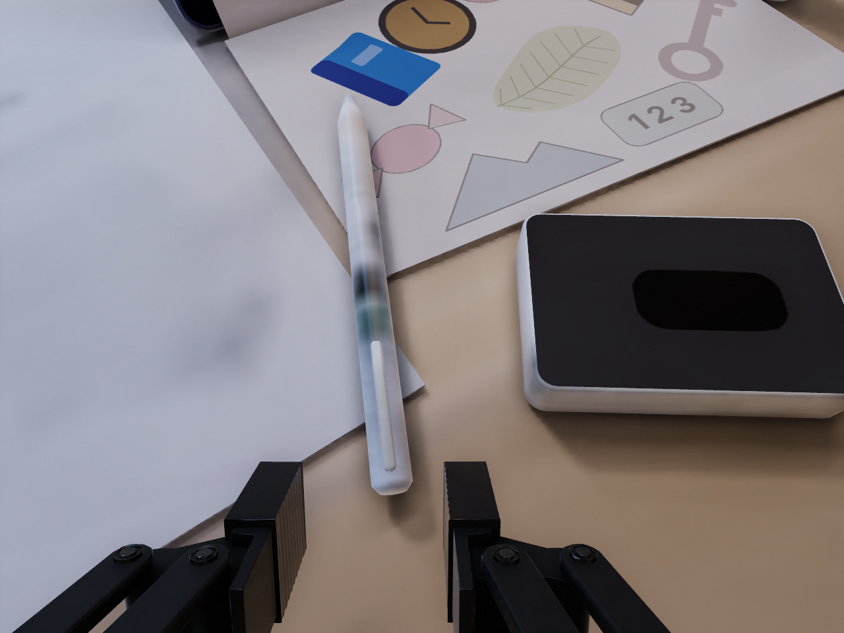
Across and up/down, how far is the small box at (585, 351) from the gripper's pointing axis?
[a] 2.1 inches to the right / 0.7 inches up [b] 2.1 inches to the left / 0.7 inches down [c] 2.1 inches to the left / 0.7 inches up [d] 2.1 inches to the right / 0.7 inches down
[a]
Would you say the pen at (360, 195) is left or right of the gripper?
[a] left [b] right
[a]
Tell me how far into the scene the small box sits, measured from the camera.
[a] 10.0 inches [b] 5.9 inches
[b]
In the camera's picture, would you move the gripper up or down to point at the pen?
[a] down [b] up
[b]
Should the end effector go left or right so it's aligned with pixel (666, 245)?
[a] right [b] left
[a]
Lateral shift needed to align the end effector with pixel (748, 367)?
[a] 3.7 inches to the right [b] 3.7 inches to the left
[a]
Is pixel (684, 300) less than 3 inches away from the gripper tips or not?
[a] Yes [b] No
[b]
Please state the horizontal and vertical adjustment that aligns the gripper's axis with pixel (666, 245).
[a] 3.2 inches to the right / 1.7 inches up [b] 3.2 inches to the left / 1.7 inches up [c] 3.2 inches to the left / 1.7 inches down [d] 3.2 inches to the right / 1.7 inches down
[a]
